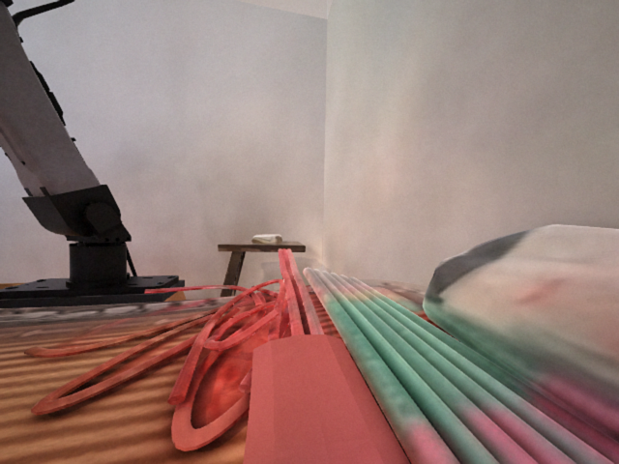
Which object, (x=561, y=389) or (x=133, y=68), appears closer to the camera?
(x=561, y=389)

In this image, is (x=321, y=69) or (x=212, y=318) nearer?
(x=212, y=318)

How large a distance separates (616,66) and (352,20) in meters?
0.781

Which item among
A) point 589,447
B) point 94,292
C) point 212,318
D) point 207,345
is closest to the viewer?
point 589,447

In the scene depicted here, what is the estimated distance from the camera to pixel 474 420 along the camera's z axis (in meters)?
0.074

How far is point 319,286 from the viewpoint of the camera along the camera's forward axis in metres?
0.209

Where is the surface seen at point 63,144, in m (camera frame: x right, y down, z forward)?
(-0.314, -0.112, 0.267)

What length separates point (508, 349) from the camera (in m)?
0.100

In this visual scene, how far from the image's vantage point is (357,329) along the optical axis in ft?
0.432

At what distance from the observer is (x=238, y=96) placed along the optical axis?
0.939 m

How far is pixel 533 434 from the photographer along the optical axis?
69 mm

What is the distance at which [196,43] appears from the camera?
90.1 centimetres

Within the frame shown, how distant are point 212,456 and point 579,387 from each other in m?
0.137

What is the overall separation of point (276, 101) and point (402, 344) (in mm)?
1105

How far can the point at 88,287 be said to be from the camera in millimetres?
293

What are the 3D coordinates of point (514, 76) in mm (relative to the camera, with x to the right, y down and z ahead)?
(222, -169, 227)
